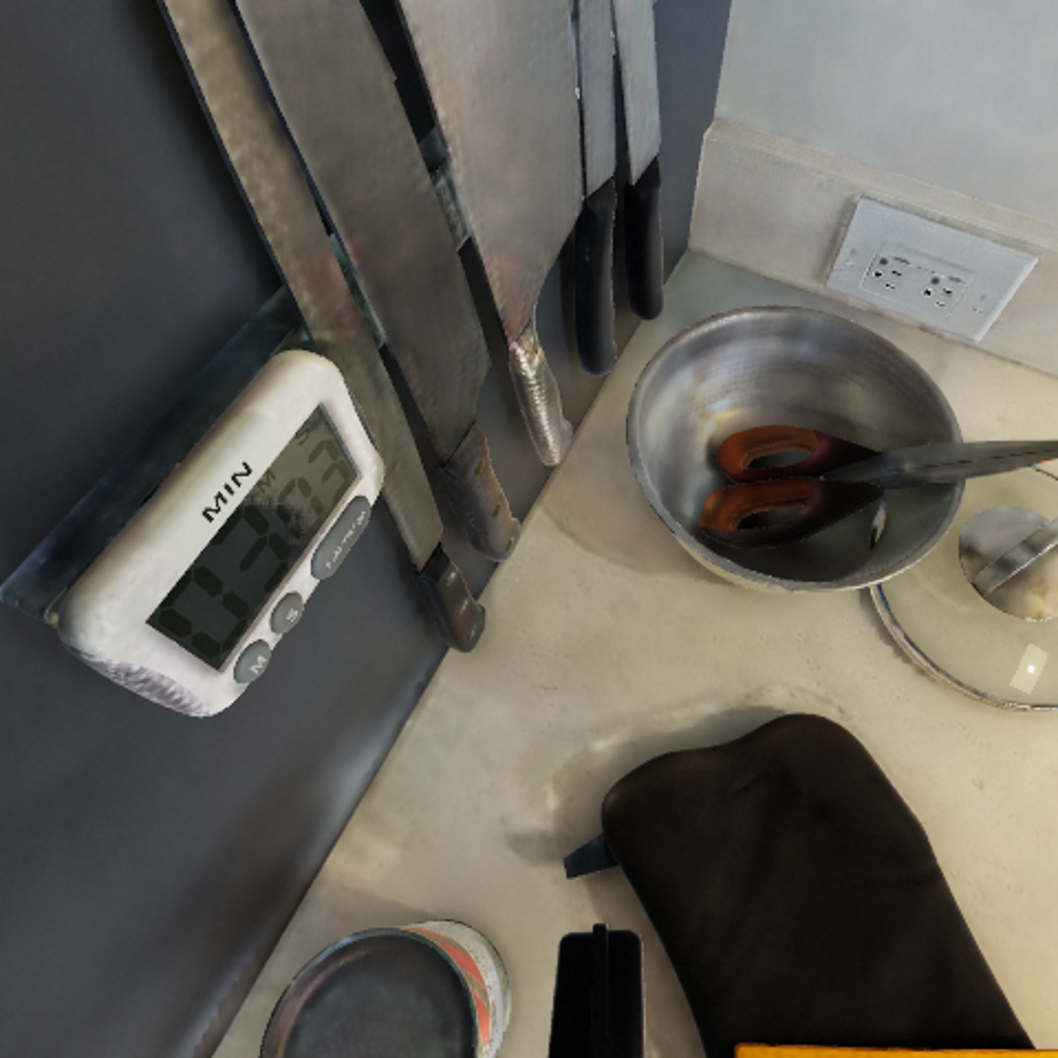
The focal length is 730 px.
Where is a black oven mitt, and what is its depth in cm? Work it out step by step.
Position in the image: (805, 889)
Edge pixels: (681, 985), (936, 856)
Apparent size = sqrt((936 - 681)^2 + (985 - 856)^2) = 286 px
Physical size ≈ 13.7 cm
Distance = focal length * physical size / apparent size = 730 * 13.7 / 286 = 35.0 cm
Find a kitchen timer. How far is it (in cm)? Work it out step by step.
Position in the image: (265, 514)
Edge pixels: (115, 683), (361, 410)
Apparent size = sqrt((361 - 115)^2 + (683 - 410)^2) = 367 px
Physical size ≈ 8.4 cm
Distance = focal length * physical size / apparent size = 730 * 8.4 / 367 = 16.7 cm
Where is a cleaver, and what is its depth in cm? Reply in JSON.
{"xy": [472, 60], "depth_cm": 20.1}
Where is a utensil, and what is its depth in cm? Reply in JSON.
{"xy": [823, 494], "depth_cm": 43.8}
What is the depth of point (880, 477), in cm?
43.1
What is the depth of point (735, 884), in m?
0.344
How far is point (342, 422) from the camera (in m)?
0.188
